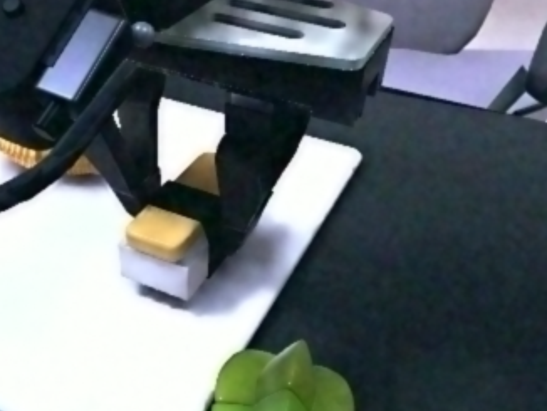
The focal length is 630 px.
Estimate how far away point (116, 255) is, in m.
0.32
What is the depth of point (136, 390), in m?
0.26
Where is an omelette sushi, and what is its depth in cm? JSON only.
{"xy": [163, 237], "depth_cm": 26.8}
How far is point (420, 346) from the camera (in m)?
0.29
